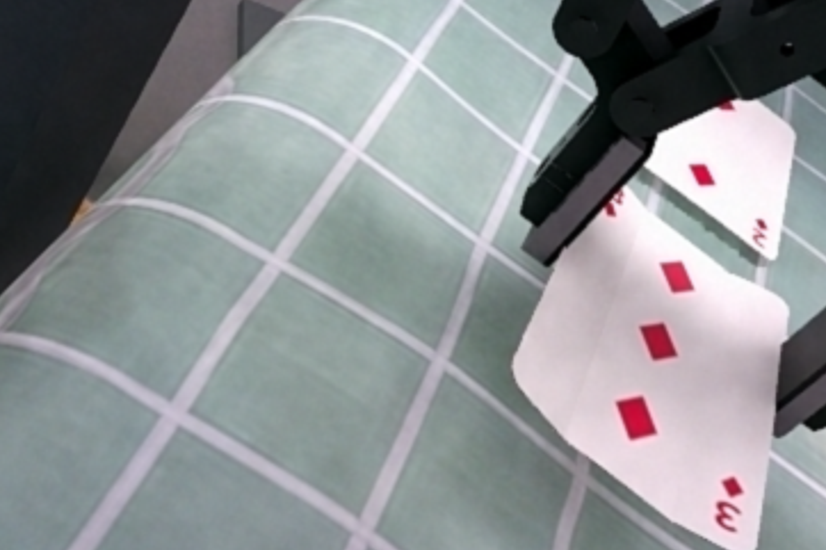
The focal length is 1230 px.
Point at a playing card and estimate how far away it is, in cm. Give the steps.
Position in the image: (692, 439)
Endpoints: (547, 280), (771, 443)
Size in the image = sqrt((771 - 547)^2 + (443 - 280)^2) = 277 px
Physical size: about 5.5 cm
Depth = focal length * physical size / size in the image = 1230 * 5.5 / 277 = 24.4 cm
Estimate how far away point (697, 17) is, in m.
0.24
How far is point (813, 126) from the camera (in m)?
0.43
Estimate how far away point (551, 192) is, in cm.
25.4
